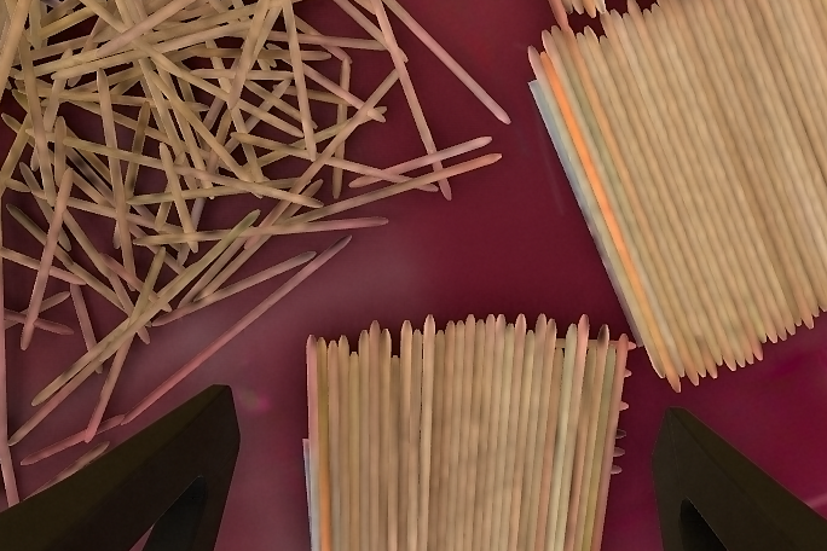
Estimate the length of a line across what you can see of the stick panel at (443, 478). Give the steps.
True span ≈ 5.9 cm
Edges: (305, 483), (610, 474)
Apparent span = √((610 − 305)² + (483 − 474)²) = 305 px
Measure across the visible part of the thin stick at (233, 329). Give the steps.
True span ≈ 5.9 cm
Edges: (120, 423), (350, 235)
Apparent span = √((350 − 120)² + (423 − 235)²) = 297 px
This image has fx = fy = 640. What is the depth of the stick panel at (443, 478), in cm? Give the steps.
Depth = focal length × true span / apparent span = 640 × 5.9 / 305 = 12.4 cm
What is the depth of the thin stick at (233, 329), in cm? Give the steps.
Depth = focal length × true span / apparent span = 640 × 5.9 / 297 = 12.7 cm
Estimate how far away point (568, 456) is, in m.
0.123
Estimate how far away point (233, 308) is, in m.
0.125
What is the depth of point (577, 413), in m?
0.123
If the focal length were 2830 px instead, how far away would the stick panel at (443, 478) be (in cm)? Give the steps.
Depth = focal length × true span / apparent span = 2830 × 5.9 / 305 = 54.7 cm
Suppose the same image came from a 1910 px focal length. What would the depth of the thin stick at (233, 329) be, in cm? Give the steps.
Depth = focal length × true span / apparent span = 1910 × 5.9 / 297 = 37.9 cm
